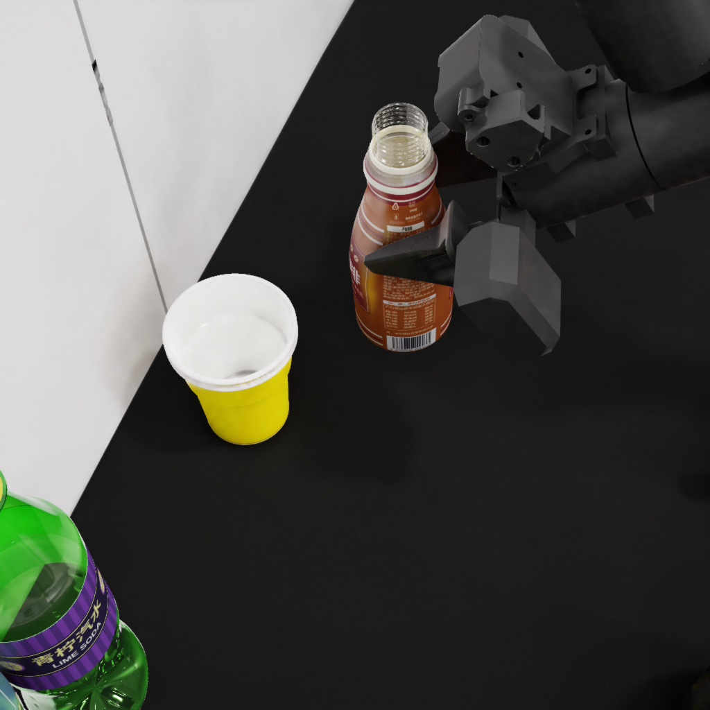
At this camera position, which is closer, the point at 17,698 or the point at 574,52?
the point at 17,698

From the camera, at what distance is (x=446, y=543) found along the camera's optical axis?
0.673 m

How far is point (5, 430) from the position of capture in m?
0.598

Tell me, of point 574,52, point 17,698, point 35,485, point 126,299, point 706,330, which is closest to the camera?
point 17,698

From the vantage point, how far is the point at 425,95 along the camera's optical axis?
872 mm

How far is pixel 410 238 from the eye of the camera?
0.601 m

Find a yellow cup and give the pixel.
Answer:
(210, 320)

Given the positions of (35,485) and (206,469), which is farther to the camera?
(206,469)

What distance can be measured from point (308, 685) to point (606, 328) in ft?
0.951

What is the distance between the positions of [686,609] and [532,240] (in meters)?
0.227

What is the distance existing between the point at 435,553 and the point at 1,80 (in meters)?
0.341

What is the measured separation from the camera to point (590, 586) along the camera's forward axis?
0.655m

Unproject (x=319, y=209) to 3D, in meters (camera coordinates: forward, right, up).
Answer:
(0.815, -0.024, 0.100)

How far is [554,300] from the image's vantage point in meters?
0.560

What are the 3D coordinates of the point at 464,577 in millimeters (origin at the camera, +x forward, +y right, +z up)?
(661, 61, -124)

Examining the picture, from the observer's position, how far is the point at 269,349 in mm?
711

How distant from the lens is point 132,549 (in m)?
0.679

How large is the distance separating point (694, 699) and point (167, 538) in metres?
0.298
